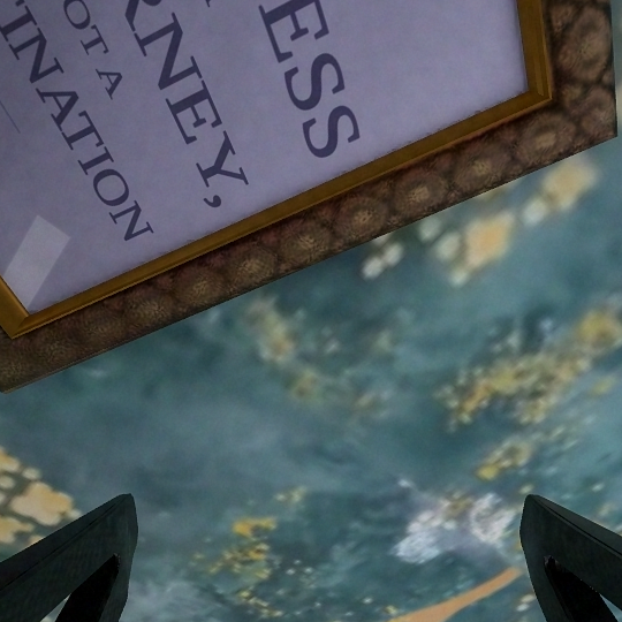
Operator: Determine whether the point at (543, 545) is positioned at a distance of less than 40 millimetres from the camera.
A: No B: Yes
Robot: A
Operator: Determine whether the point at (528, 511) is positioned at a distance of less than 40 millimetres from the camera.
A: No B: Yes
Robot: A
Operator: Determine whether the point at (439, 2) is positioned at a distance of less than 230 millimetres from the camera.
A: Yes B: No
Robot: A
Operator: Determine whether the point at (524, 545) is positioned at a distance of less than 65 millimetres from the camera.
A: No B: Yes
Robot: A
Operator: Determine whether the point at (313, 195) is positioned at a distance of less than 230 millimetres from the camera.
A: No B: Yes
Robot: B
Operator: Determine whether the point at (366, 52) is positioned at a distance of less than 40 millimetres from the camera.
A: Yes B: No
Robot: B
